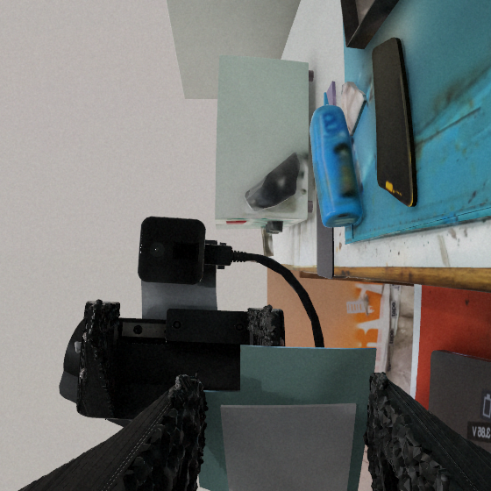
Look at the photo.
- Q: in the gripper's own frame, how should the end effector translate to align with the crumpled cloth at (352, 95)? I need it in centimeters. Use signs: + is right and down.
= (+6.9, -6.6)
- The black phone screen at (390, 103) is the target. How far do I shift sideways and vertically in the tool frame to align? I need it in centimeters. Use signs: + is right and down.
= (+8.2, -6.3)
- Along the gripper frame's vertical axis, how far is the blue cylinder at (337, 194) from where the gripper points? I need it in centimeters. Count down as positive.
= +2.3
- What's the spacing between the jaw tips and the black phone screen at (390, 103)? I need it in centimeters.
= 25.8
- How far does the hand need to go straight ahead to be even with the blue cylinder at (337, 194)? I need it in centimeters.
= 27.8
